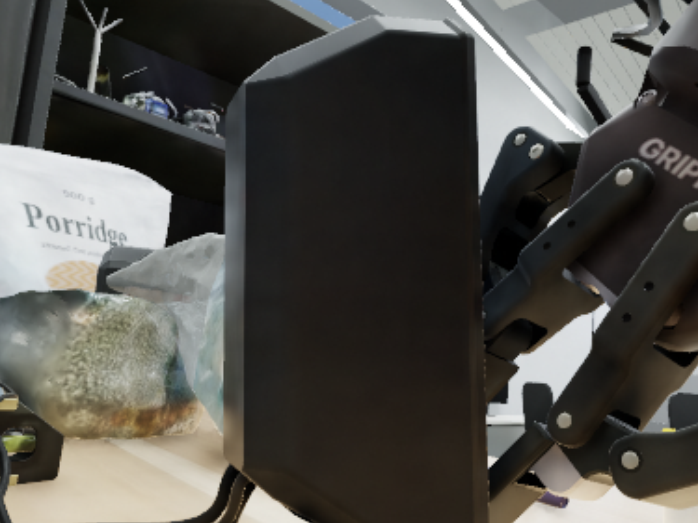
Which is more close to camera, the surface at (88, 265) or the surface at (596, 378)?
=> the surface at (596, 378)
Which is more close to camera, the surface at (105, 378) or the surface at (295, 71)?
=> the surface at (295, 71)
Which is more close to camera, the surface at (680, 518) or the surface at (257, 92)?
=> the surface at (257, 92)
